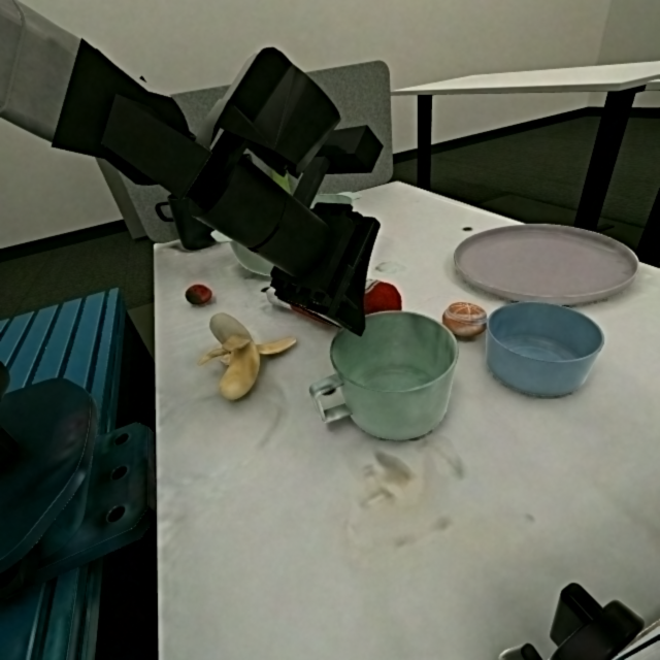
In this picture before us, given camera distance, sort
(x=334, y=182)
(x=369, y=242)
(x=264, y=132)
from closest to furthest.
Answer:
(x=264, y=132), (x=369, y=242), (x=334, y=182)

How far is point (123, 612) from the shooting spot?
0.371 m

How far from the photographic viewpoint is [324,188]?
108.8 centimetres

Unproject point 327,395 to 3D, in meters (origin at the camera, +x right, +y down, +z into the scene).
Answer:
(-0.003, 0.079, 0.442)

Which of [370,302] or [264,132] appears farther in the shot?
[370,302]

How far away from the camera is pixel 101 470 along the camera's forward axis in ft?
1.250

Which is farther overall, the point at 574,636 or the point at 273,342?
the point at 273,342

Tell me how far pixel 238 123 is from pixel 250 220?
61mm

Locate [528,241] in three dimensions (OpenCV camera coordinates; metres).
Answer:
(0.375, -0.166, 0.691)

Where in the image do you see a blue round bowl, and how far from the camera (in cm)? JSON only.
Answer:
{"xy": [557, 344], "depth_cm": 45.0}

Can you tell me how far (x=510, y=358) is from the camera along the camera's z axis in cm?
38.5

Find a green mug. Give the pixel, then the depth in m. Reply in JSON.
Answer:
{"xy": [393, 386], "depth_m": 0.434}

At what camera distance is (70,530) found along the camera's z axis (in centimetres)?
32.3

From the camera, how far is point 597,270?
0.579 m

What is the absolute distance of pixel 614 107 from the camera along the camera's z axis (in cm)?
139.2

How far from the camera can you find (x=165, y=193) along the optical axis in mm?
925

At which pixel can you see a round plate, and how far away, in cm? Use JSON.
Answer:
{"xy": [612, 265], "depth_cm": 58.5}

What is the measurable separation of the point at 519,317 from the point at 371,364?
19.4 centimetres

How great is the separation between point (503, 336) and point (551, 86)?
153.3 cm

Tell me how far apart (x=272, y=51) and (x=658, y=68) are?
1.961 m

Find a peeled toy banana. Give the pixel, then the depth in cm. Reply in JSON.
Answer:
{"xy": [238, 371], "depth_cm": 44.6}

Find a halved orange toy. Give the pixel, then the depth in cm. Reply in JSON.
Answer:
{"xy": [466, 323], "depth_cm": 46.9}
